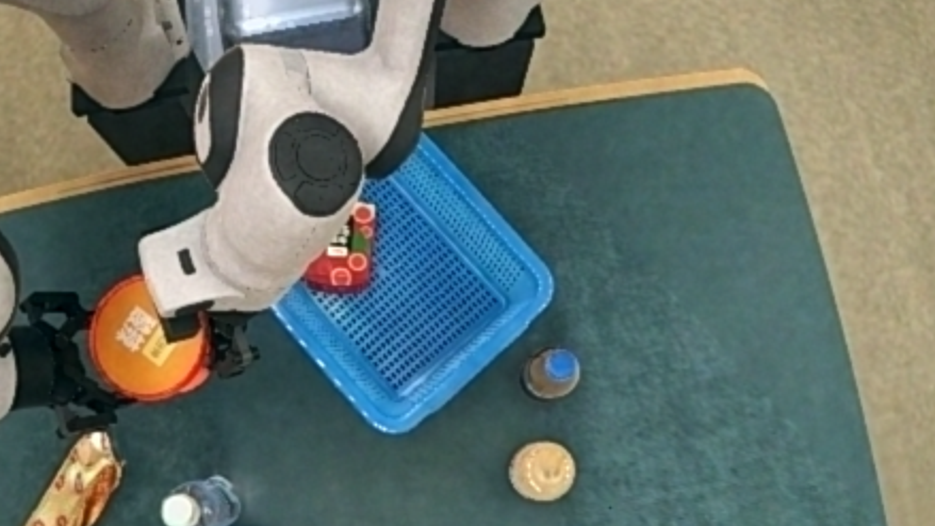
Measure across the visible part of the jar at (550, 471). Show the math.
Real size ≈ 7.2 cm
Edges: (511, 471), (575, 471)
Size in the image = 575 − 511 = 64 px
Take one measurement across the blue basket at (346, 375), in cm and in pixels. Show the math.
Real size ≈ 26.8 cm
Edges: (321, 368), (493, 210)
Size in the image = √((493 − 321)² + (368 − 210)²) = 234 px
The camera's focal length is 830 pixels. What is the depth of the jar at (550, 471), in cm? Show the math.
Depth = focal length × real size / size in the image = 830 × 7.2 / 64 = 93.4 cm
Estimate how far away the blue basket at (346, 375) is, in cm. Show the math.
Depth = focal length × real size / size in the image = 830 × 26.8 / 234 = 95.1 cm
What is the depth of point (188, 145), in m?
1.208
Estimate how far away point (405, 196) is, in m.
1.063
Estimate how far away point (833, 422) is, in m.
1.069
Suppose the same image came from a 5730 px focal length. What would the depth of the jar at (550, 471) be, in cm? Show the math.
Depth = focal length × real size / size in the image = 5730 × 7.2 / 64 = 644.6 cm
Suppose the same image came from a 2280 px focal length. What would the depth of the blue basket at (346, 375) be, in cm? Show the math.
Depth = focal length × real size / size in the image = 2280 × 26.8 / 234 = 261.1 cm
